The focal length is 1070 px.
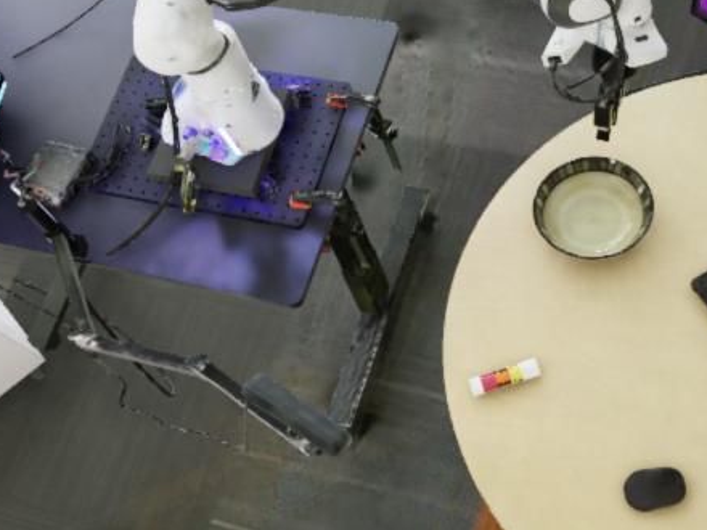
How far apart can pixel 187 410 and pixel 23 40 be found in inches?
37.48

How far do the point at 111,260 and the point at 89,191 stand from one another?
161 mm

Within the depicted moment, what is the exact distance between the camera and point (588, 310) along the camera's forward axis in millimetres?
1775

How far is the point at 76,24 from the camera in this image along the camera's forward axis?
220.6 centimetres

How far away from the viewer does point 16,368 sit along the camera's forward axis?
2.63 metres

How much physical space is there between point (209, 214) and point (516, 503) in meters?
0.75

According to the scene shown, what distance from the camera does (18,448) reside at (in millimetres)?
2691

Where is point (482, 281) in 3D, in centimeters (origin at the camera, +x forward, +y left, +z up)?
(183.9, -22.3, -2.9)

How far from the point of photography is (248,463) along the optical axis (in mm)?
2549

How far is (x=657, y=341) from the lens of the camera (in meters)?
1.73

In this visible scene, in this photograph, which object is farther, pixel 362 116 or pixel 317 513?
pixel 317 513

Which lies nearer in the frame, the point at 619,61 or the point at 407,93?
the point at 619,61

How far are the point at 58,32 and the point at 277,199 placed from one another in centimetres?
64.8

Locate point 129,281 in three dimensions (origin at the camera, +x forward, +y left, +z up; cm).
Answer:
(284.9, 59.2, -4.6)

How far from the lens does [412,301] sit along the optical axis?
2.66 m

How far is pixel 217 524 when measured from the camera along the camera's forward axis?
249.5cm
